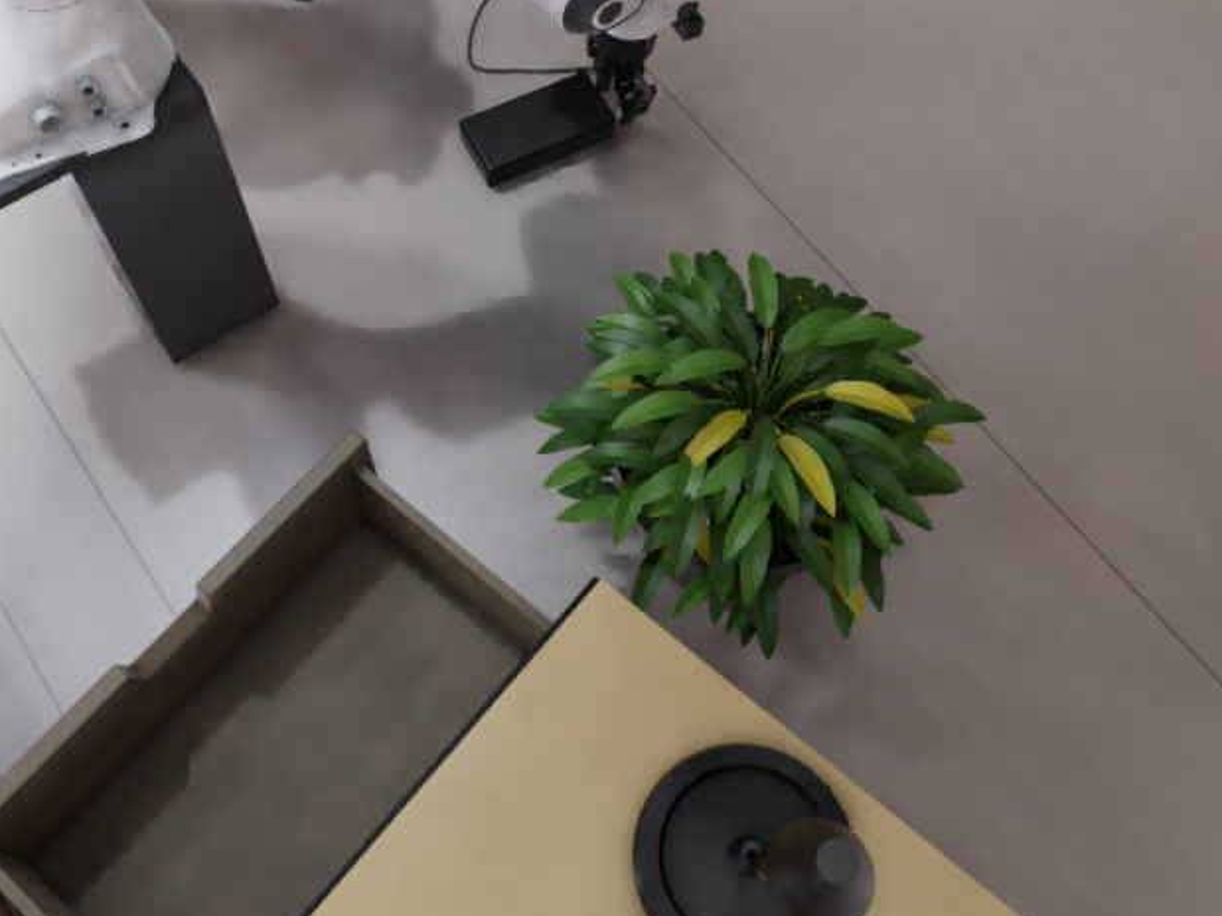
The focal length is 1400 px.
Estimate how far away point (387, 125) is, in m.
1.786
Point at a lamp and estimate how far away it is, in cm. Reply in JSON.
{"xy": [763, 903], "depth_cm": 98.8}
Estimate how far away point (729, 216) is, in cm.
173.3
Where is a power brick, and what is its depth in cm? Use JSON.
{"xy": [543, 117], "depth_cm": 174.7}
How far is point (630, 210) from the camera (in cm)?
173.3
